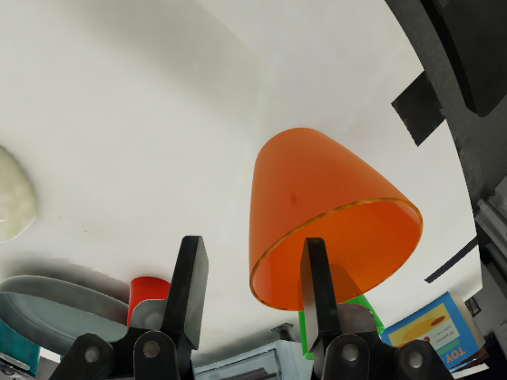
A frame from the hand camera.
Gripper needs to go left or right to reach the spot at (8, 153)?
left

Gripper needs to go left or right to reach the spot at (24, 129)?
left

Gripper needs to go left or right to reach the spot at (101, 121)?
left

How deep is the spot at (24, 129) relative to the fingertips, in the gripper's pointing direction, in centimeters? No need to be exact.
5cm

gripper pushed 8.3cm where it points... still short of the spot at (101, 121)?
no

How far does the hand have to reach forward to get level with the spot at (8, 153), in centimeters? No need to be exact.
4cm

